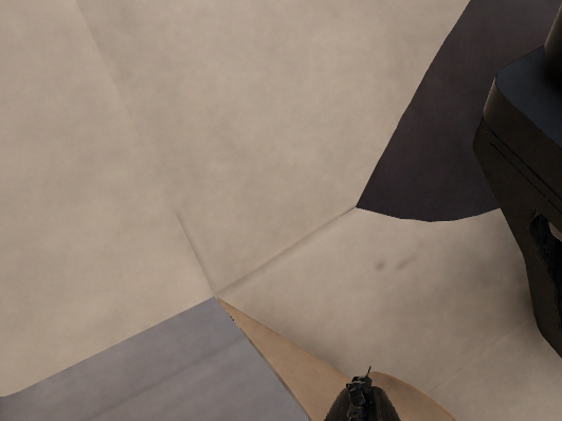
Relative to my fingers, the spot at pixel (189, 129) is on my left.
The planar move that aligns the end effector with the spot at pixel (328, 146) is 1 cm to the left and 3 cm up.
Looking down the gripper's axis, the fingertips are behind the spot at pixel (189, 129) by 3 cm.
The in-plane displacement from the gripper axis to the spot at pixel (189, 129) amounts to 3 cm to the left and 4 cm up.
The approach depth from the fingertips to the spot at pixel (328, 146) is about 4 cm.
